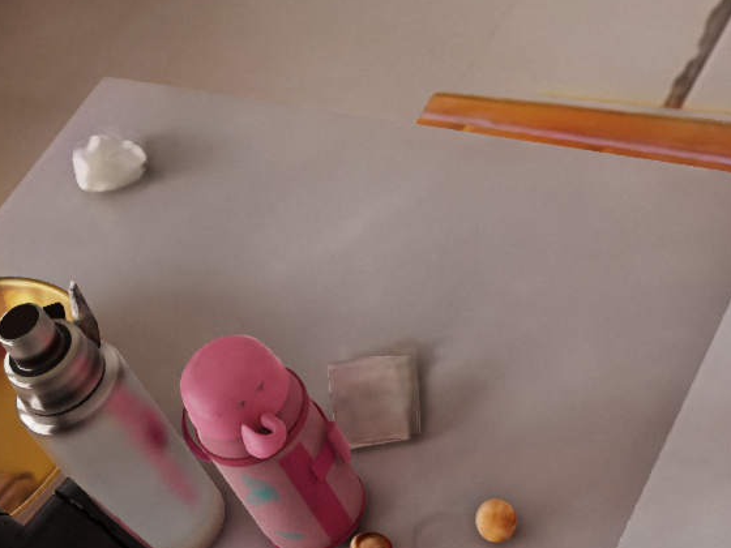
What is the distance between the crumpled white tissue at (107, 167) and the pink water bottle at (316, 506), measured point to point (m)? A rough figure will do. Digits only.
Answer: 0.6
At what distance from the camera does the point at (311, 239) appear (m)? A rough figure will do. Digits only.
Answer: 1.6
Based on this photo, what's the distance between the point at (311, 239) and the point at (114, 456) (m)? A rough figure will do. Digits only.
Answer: 0.4
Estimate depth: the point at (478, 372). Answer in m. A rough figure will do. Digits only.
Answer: 1.4
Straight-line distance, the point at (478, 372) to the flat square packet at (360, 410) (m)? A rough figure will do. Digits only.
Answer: 0.1
